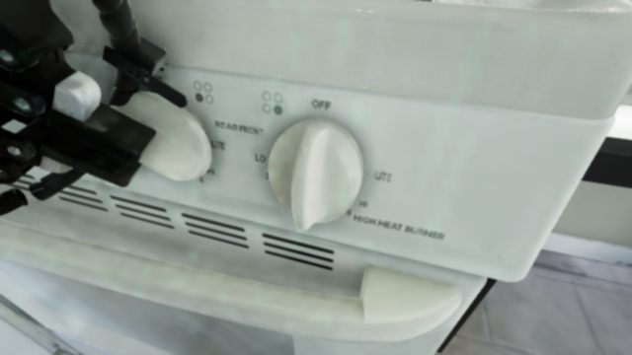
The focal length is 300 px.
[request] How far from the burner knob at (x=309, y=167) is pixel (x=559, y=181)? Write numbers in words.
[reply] Eleven centimetres
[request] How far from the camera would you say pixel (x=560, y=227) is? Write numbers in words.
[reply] One hundred eight centimetres
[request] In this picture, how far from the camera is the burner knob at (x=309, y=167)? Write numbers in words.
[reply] Thirteen centimetres
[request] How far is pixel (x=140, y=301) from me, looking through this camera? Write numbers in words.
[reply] Thirty-six centimetres
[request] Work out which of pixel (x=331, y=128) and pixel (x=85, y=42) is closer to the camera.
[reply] Pixel (x=331, y=128)
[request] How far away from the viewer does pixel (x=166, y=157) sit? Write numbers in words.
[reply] Sixteen centimetres
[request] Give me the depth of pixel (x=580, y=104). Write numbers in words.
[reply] Eleven centimetres
